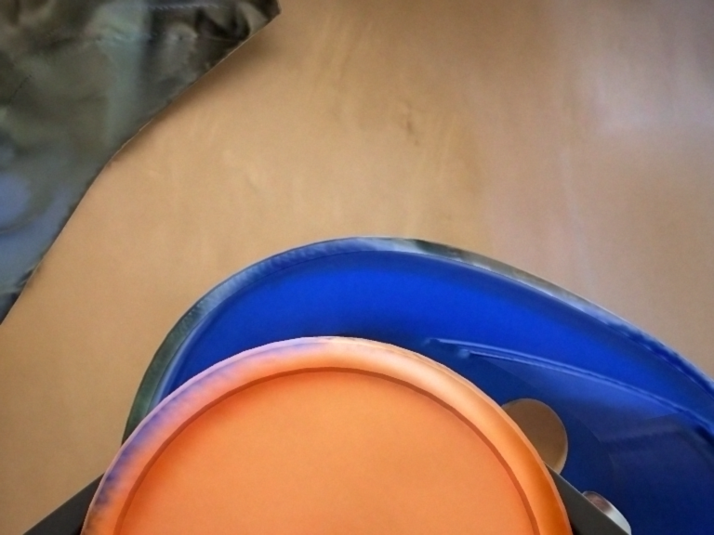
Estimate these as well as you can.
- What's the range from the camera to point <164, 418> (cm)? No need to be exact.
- 8 cm
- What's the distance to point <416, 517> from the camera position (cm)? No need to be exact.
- 8 cm
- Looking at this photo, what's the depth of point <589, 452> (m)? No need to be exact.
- 0.31 m
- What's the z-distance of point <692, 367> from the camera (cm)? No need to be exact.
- 22 cm
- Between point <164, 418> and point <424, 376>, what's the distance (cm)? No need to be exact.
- 3 cm
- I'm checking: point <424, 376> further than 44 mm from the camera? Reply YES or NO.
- YES
